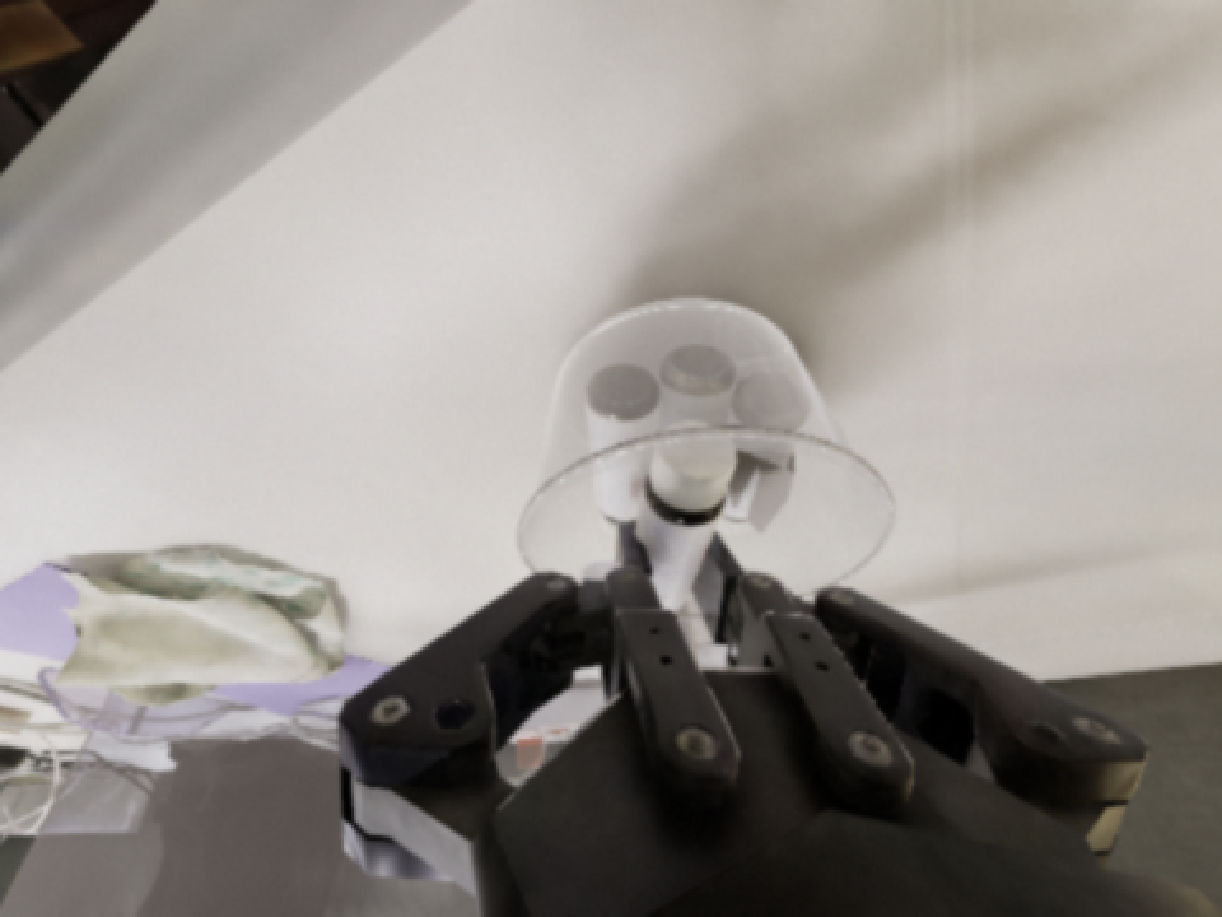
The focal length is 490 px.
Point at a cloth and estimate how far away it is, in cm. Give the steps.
Pixel: (148, 643)
Edges: (79, 640), (333, 608)
Apparent span = sqrt((333 - 79)**2 + (640 - 608)**2) = 256 px
Physical span ~ 18.7 cm
Distance = focal length * physical span / apparent span = 490 * 18.7 / 256 = 35.8 cm
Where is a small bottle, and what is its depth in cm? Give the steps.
Pixel: (663, 541)
Edges: (636, 537), (704, 555)
Apparent span = sqrt((704 - 636)**2 + (555 - 537)**2) = 70 px
Physical span ~ 2.1 cm
Distance = focal length * physical span / apparent span = 490 * 2.1 / 70 = 14.7 cm
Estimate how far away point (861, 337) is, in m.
0.182
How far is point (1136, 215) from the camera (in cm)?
14.7
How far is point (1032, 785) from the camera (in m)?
0.079
